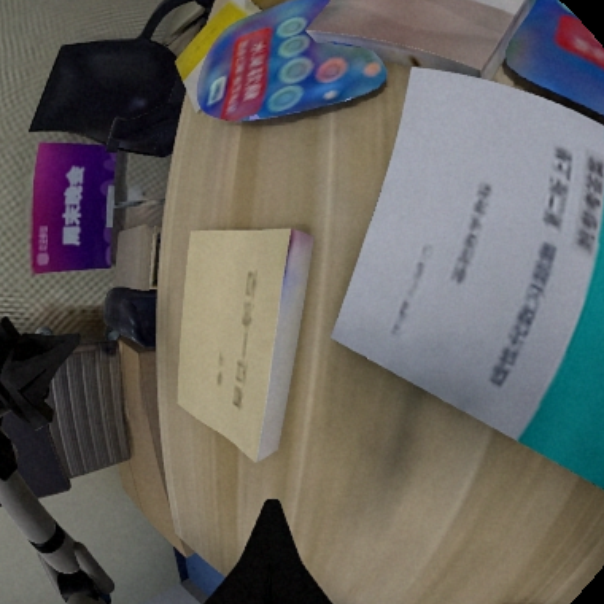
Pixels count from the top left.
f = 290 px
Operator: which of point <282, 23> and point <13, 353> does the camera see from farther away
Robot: Point <282, 23>
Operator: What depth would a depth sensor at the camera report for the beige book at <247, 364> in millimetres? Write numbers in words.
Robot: Two hundred twenty-six millimetres
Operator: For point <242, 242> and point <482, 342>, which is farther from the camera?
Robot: Point <242, 242>
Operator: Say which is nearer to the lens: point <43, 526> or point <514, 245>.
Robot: Point <514, 245>
